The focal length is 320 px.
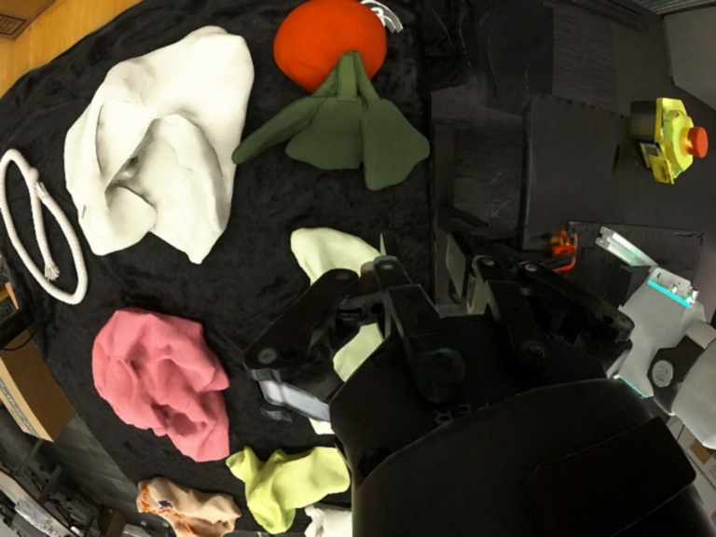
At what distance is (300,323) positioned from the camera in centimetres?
9.9

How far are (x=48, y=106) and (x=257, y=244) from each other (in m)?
0.312

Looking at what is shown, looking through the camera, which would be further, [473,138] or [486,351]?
[473,138]

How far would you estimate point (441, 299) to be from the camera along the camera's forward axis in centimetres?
133.7

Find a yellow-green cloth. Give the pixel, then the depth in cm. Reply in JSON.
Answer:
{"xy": [306, 476], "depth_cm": 36.3}

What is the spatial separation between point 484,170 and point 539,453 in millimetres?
1280

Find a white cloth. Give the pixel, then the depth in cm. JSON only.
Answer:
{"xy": [143, 154], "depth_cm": 22.9}

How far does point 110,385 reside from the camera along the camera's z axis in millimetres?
276

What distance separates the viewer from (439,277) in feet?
3.798

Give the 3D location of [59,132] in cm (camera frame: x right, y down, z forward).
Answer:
(-33.2, -15.1, 21.9)

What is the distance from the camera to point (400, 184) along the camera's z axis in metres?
0.273

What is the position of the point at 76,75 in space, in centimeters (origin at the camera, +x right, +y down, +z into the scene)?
(-29.9, -20.5, 19.9)

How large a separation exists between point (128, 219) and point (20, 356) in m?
0.756

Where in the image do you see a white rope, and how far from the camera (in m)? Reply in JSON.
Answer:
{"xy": [30, 178], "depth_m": 0.218}

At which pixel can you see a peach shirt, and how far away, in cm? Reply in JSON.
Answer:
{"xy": [173, 499], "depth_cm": 39.7}

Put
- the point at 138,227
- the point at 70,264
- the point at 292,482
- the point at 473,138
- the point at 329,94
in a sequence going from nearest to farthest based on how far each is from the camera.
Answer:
1. the point at 329,94
2. the point at 138,227
3. the point at 70,264
4. the point at 292,482
5. the point at 473,138

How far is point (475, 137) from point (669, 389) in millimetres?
1093

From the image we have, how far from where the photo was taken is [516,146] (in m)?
1.119

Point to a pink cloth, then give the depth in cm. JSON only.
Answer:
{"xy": [172, 384], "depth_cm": 29.1}

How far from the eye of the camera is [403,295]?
0.321 feet

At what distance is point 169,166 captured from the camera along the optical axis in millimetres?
239

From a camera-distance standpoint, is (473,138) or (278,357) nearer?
(278,357)
